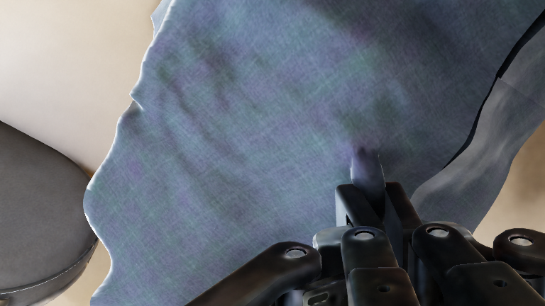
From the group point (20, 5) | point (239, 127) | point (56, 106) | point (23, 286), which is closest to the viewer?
point (239, 127)

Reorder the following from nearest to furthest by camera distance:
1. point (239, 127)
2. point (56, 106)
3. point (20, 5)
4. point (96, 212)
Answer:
point (239, 127) < point (96, 212) < point (20, 5) < point (56, 106)

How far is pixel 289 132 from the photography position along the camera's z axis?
0.586ft

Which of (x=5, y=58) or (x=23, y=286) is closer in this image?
(x=23, y=286)

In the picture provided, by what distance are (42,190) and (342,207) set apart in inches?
18.07

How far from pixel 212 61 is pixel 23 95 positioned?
466 millimetres

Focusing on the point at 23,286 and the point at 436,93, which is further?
the point at 23,286

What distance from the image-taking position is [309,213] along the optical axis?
19.0 cm

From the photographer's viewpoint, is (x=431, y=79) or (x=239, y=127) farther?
(x=239, y=127)

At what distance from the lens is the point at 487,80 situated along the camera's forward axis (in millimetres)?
176

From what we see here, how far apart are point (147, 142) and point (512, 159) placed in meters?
0.168

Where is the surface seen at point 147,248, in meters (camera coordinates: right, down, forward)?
(-0.053, 0.041, 0.209)

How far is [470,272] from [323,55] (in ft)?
0.293

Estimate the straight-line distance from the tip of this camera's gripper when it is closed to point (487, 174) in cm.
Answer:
7.7

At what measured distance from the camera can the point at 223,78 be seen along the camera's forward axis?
7.36 inches

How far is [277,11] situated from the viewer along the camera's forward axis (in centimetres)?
16.0

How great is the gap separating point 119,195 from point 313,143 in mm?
91

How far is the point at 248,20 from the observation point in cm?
17.0

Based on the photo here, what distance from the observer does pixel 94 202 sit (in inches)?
8.52

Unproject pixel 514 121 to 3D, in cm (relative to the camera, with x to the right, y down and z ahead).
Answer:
(10.2, -1.3, 20.7)

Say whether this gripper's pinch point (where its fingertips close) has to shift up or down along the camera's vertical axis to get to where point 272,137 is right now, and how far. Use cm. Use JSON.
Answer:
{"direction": "up", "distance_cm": 2.5}

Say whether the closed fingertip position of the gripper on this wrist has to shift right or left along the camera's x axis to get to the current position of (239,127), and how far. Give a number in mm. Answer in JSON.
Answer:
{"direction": "left", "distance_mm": 45}

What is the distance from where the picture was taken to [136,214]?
0.687 ft

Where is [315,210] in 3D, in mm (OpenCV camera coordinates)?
(16, 22, 188)

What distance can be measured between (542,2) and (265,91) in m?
0.099

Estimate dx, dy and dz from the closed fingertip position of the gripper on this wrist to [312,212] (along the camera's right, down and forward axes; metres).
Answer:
(-0.017, 0.003, 0.019)

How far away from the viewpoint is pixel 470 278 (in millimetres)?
95
